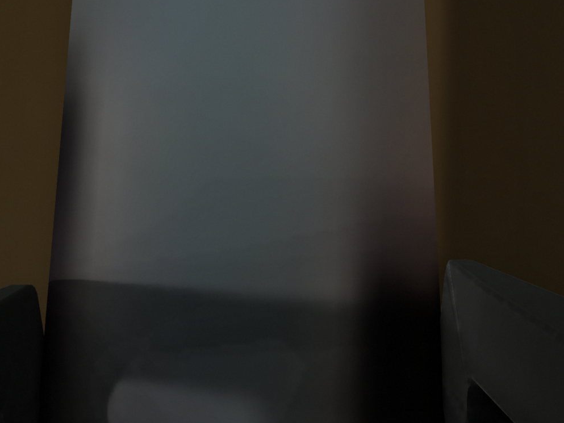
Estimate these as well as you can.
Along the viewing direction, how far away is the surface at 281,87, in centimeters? Approximately 9.8 cm.
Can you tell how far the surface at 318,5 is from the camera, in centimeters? The depth is 9.9 cm.
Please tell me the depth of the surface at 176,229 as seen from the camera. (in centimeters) About 9.5 cm from the camera.
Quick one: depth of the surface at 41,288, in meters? Approximately 0.178 m.
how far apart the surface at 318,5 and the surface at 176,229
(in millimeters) Just about 32 mm.
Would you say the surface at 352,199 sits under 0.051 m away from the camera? no
